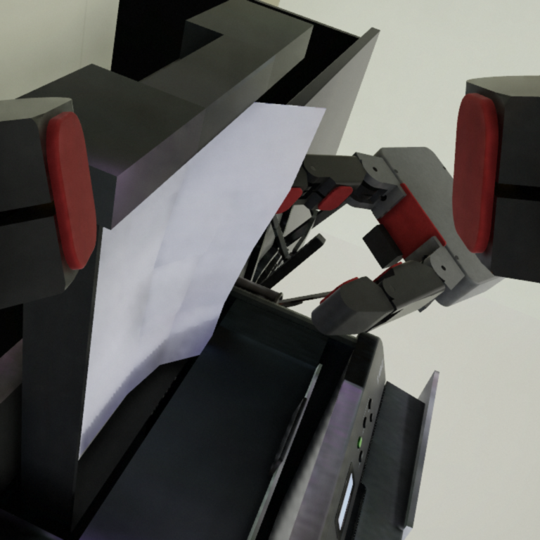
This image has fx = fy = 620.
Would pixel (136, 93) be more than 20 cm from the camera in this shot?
yes
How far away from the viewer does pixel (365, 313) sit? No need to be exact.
~49 cm
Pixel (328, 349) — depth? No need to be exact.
~64 cm
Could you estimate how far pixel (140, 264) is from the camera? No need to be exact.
~46 cm
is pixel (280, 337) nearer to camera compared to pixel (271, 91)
yes
